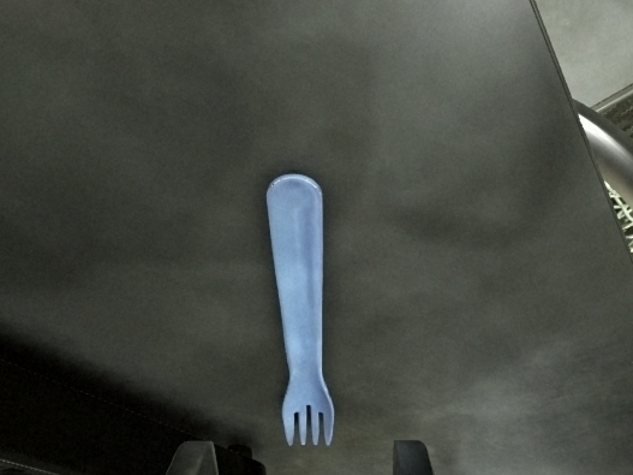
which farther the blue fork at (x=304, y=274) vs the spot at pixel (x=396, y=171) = blue fork at (x=304, y=274)
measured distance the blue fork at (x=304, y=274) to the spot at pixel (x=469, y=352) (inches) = 3.6
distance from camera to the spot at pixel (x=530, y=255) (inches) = 5.6
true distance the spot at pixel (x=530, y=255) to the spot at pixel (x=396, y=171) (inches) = 2.4
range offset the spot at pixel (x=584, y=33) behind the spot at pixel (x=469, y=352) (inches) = 28.0
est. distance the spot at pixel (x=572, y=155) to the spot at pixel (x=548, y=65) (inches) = 1.1
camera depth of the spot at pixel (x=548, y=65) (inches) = 4.0
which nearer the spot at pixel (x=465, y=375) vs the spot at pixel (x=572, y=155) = spot at pixel (x=572, y=155)
